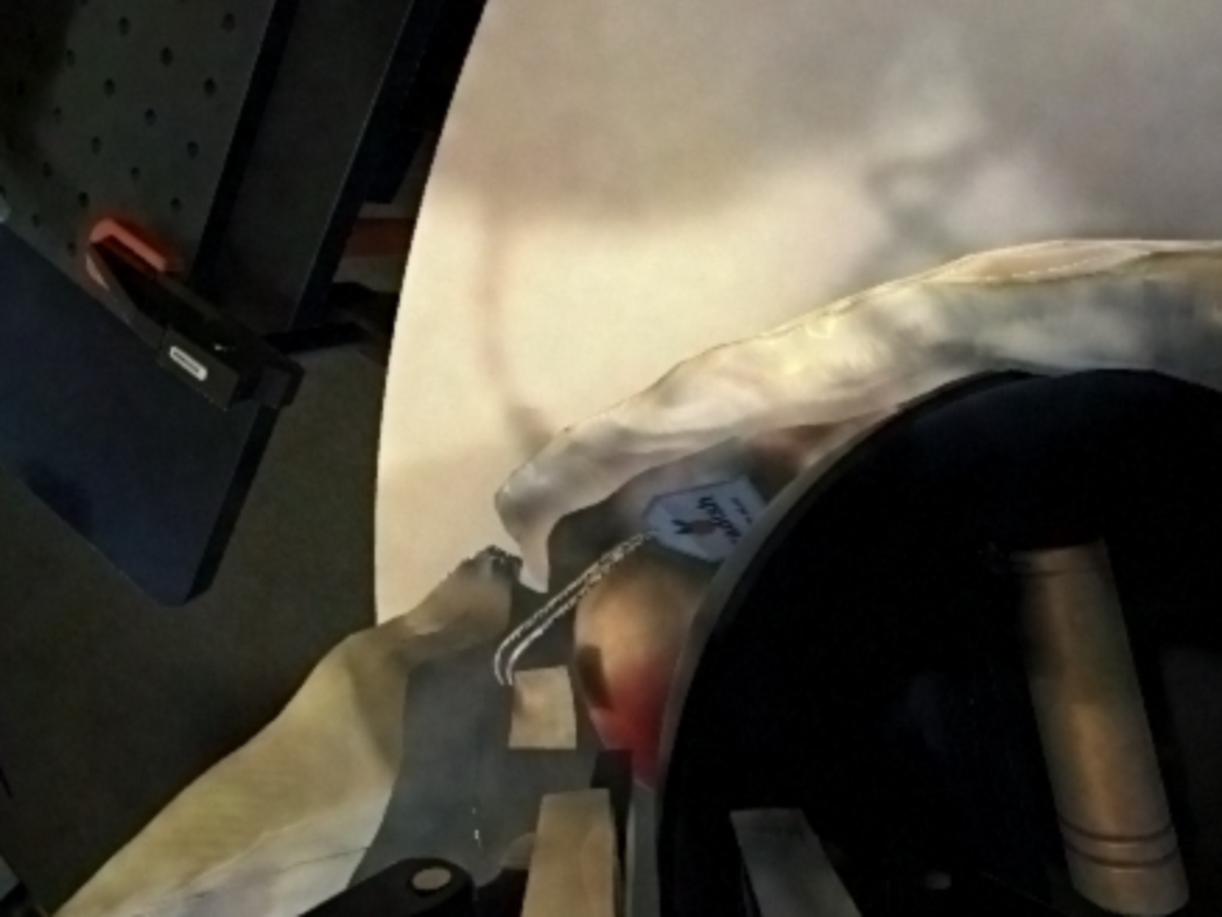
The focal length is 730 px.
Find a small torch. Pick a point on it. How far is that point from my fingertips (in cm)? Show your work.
Where the fingertips would meet: at (665, 805), depth: about 14.1 cm
Small torch: at (1150, 876), depth: about 16.7 cm
Forward = object depth - fingertip depth = 16.7 - 14.1 = 2.6 cm
Right of the fingertips: about 11.3 cm
Down from the fingertips: about 3.1 cm
Straight-line distance = sqrt(forward^2 + right^2 + down^2) = sqrt(2.6^2 + 11.3^2 + 3.1^2) = 12.0 cm
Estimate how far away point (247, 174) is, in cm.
30.5
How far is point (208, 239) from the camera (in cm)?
30.9
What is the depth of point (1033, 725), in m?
0.199
